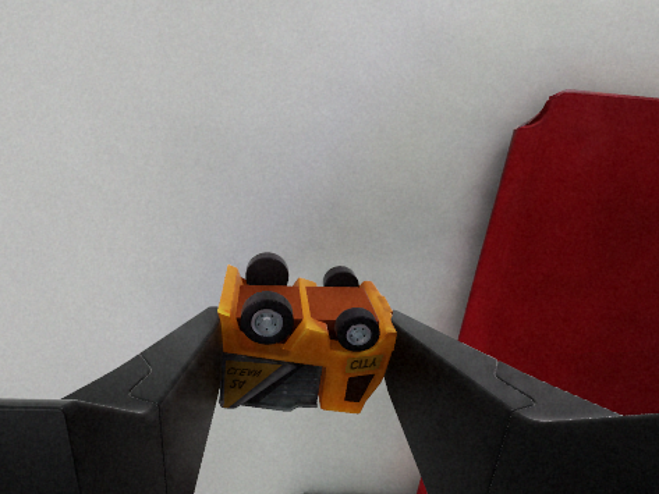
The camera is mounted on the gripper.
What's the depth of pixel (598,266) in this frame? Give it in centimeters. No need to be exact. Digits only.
19
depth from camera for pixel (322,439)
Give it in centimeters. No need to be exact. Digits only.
22
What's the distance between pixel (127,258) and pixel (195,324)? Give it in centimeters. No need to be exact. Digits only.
10
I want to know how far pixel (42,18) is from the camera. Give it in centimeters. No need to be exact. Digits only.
14
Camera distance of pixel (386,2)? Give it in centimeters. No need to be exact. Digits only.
15
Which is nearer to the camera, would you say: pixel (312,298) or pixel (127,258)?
pixel (312,298)
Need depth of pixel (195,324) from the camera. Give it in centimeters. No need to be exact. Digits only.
9
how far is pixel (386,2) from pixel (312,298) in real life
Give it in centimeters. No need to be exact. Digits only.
11
